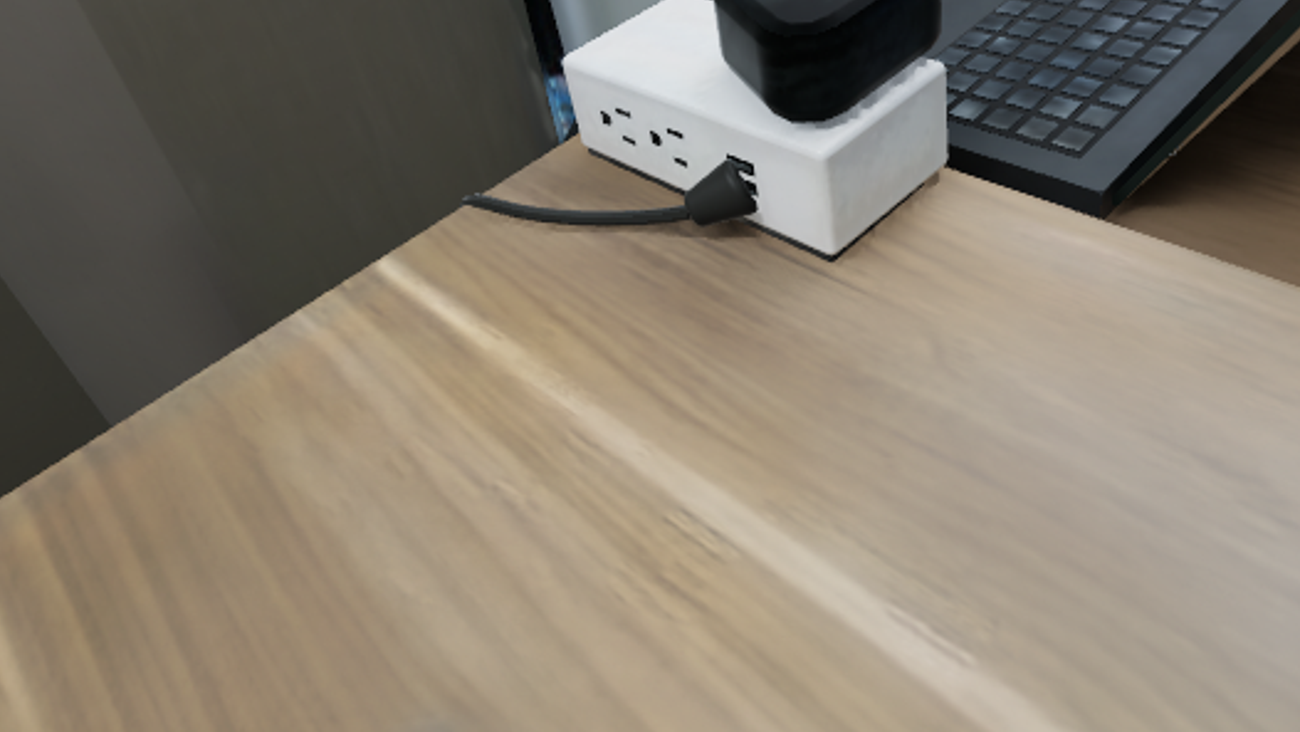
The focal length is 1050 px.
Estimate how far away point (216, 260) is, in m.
1.564
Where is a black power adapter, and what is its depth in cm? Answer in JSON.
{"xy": [774, 6], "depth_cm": 35.0}
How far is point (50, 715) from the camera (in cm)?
28.4
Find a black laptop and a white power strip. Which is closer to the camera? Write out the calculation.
Black laptop: at (1078, 72), depth ~ 47.8 cm
White power strip: at (878, 157), depth ~ 36.4 cm
Comparison: 36.4 < 47.8
Closer: white power strip
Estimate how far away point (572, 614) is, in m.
0.278
